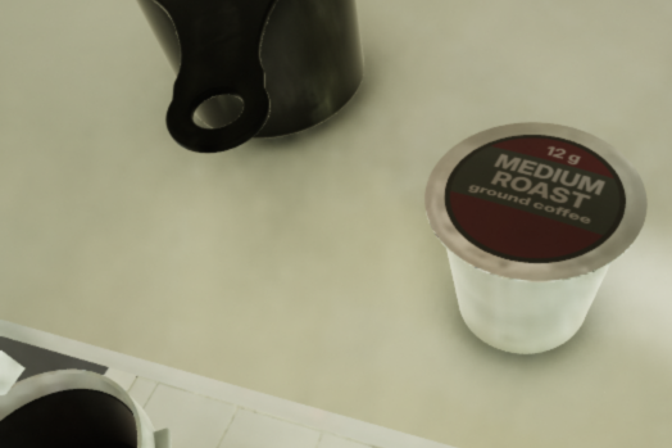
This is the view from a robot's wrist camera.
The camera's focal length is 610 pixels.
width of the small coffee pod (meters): 0.047
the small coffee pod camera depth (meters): 0.128
